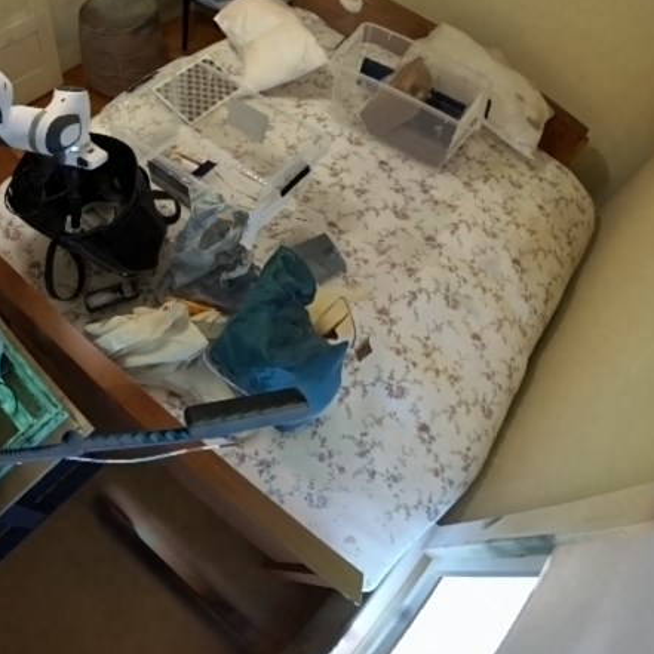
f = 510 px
Prompt: How far away does the clear bin at pixel 380,101 sit from the point where this was shot? Tell me briefly.
Response: About 1.59m from the camera.

Prompt: Work out whether the white pillow at pixel 281,37 or the point at 138,304 is the more distant one. Tell me briefly.
Response: The white pillow at pixel 281,37 is deeper.

Prompt: What's the camera depth reading for the point at 338,31? Tell me briefly.
Response: 2.21m, roughly.

